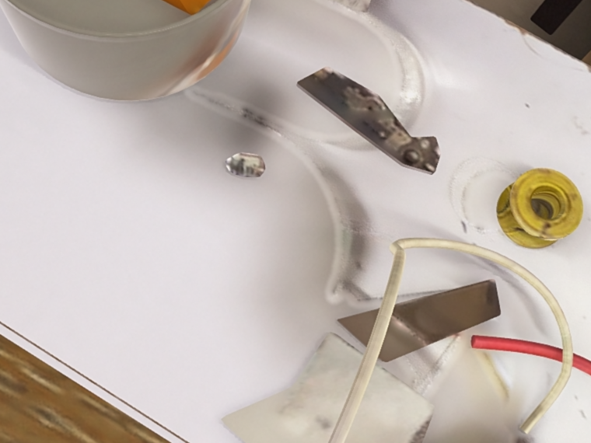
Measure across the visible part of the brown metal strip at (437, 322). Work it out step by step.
Real size ≈ 1.8 cm
Endpoints: (426, 295), (444, 338)
Size in the image = √((444 - 426)² + (338 - 295)²) = 47 px
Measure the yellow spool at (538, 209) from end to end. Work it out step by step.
Real size ≈ 3.5 cm
Endpoints: (507, 235), (573, 182)
Size in the image = √((573 - 507)² + (235 - 182)²) = 85 px
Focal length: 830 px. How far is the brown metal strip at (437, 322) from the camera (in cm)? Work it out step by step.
Depth = focal length · real size / size in the image = 830 · 1.8 / 47 = 31.8 cm
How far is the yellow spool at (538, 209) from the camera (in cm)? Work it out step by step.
Depth = focal length · real size / size in the image = 830 · 3.5 / 85 = 34.2 cm
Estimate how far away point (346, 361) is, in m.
0.328
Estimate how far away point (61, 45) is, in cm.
30.8
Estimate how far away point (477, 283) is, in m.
0.342
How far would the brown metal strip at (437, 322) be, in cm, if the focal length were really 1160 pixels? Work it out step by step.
Depth = focal length · real size / size in the image = 1160 · 1.8 / 47 = 44.4 cm
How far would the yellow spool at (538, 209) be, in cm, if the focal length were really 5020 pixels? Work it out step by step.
Depth = focal length · real size / size in the image = 5020 · 3.5 / 85 = 206.7 cm
